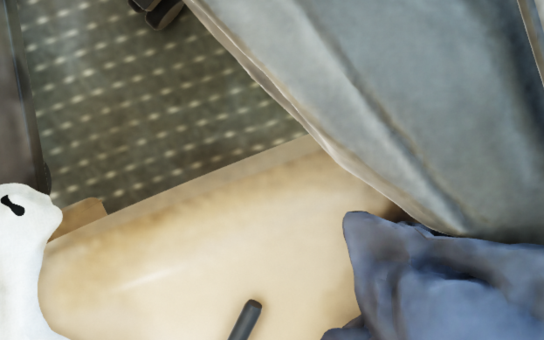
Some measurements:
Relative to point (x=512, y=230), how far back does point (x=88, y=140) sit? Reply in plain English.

I'd say 49.1 cm.

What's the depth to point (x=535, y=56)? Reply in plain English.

Around 25.3 cm.

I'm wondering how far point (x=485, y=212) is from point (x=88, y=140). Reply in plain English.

They're about 59.4 cm apart.

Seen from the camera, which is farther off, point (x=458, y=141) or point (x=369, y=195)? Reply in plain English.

Probably point (x=369, y=195).

